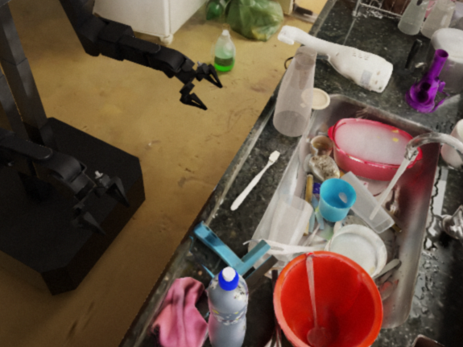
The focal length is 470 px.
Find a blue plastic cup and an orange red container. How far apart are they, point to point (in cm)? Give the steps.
Blue plastic cup: at (331, 187), depth ≈ 115.5 cm
Orange red container: at (345, 294), depth ≈ 86.9 cm
Gap across the image ≈ 15.3 cm
Depth gap = 115.5 - 86.9 = 28.6 cm
Total distance = √(gap across the image² + depth gap²) = √(15.3² + 28.6²) = 32.4 cm
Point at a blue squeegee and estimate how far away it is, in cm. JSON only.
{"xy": [250, 260], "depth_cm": 89.7}
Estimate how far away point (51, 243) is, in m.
1.78
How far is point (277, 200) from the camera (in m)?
1.14
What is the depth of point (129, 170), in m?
2.04
